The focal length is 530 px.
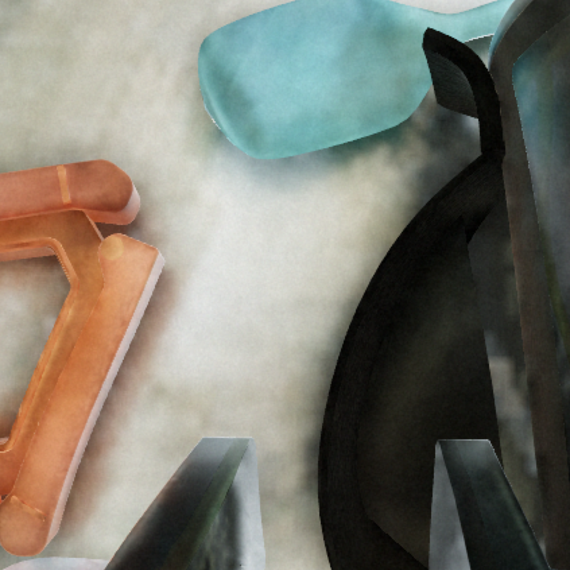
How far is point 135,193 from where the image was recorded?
4.06 inches

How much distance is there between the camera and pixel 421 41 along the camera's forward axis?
122 mm

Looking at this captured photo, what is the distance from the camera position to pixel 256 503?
66 millimetres

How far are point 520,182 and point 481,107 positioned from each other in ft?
0.057

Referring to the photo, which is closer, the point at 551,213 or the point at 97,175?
the point at 551,213

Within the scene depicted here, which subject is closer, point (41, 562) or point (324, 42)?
point (41, 562)

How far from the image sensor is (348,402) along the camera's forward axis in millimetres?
98

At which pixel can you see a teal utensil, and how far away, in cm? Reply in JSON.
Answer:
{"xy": [264, 81], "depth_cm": 11.7}

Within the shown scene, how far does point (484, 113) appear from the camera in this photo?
8.8 cm

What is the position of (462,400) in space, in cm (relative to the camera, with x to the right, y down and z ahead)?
(3.8, 2.5, 10.7)

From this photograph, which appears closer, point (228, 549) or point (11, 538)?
point (228, 549)

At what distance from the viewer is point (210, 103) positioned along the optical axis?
0.345 ft

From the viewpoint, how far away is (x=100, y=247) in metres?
0.097

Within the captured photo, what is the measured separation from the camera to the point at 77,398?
0.306 feet

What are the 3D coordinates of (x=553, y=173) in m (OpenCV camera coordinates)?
(0.040, -0.017, 0.070)

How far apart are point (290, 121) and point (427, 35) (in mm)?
38

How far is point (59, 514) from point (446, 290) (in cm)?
9.6

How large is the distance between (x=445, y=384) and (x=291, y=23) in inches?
3.56
